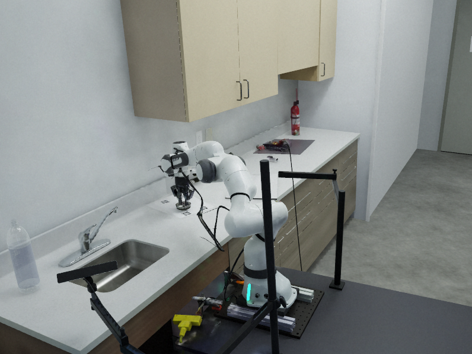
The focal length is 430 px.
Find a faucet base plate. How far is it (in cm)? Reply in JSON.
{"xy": [69, 261], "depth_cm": 182.0}
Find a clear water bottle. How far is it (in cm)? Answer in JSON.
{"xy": [17, 242], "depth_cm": 155.2}
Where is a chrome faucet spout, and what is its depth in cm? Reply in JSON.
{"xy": [85, 246], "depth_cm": 188.2}
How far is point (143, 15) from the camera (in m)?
2.02
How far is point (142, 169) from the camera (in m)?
2.36
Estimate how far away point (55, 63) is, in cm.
180.2
